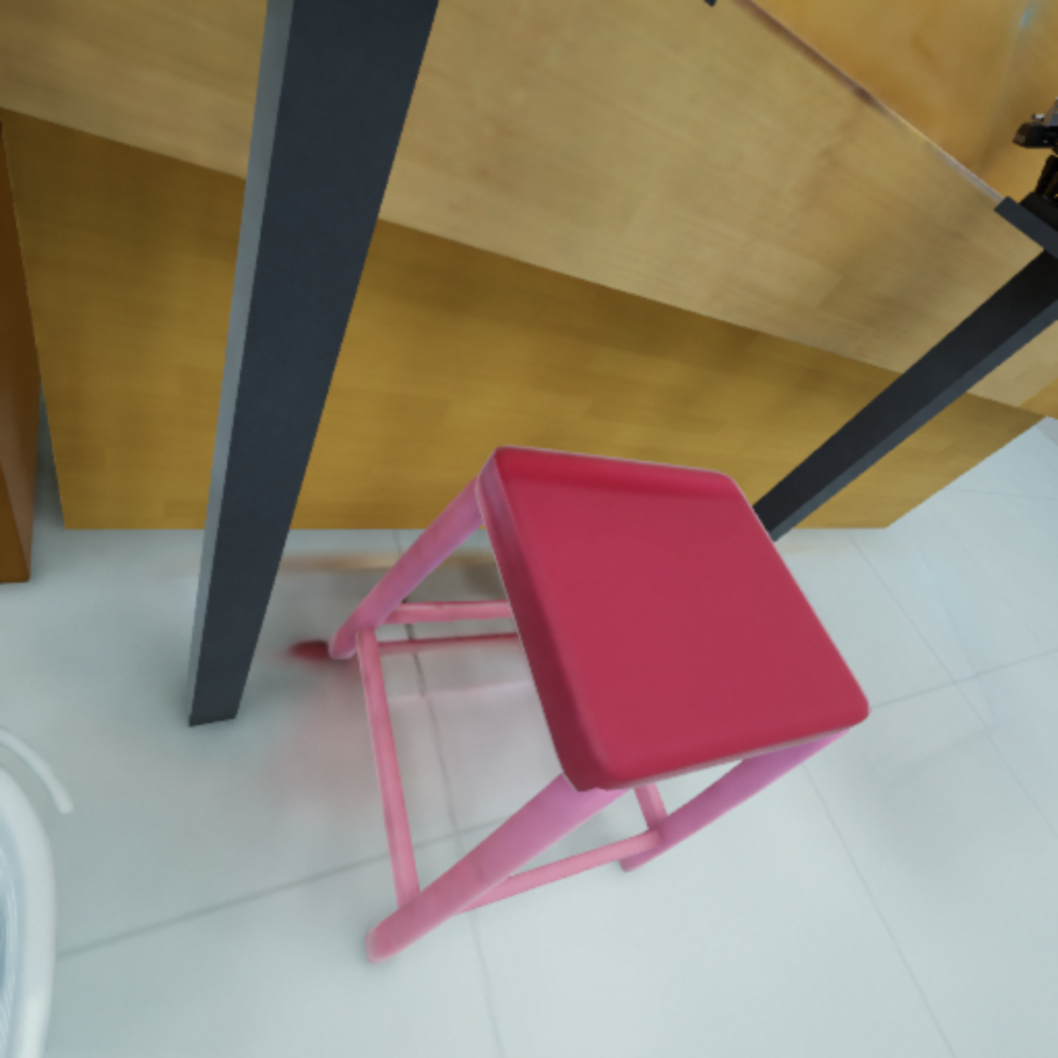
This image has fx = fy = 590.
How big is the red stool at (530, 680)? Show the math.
True span: about 42.0 cm
Endpoints: (376, 775), (768, 535)
Apparent span = sqrt((768 - 376)^2 + (775 - 535)^2) = 460 px
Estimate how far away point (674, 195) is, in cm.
44.9
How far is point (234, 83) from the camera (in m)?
0.309
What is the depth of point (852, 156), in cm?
47.3
